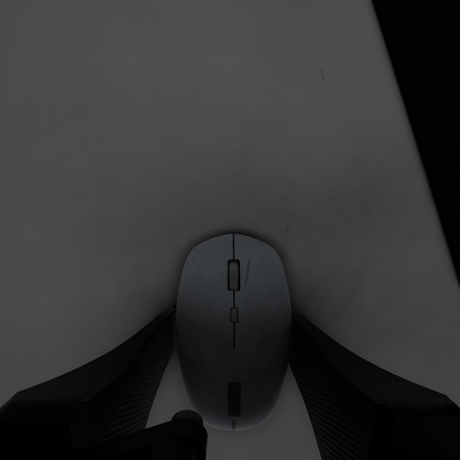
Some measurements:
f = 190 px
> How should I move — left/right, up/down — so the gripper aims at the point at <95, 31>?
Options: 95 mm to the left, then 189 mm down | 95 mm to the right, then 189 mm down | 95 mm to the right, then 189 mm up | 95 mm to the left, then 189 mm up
95 mm to the left, then 189 mm up
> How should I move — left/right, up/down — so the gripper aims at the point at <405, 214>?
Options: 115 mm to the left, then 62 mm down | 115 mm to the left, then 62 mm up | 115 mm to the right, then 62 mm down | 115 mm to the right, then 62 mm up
115 mm to the right, then 62 mm up
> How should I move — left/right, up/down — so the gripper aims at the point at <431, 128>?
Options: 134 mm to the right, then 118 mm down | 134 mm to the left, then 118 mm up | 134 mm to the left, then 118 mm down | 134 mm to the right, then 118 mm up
134 mm to the right, then 118 mm up
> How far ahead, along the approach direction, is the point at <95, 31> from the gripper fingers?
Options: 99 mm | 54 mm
54 mm
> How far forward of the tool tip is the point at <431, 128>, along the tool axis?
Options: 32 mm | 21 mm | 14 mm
32 mm
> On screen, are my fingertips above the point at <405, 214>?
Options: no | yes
no
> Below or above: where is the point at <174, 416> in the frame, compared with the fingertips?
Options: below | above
below
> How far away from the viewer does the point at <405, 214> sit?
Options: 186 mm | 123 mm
123 mm
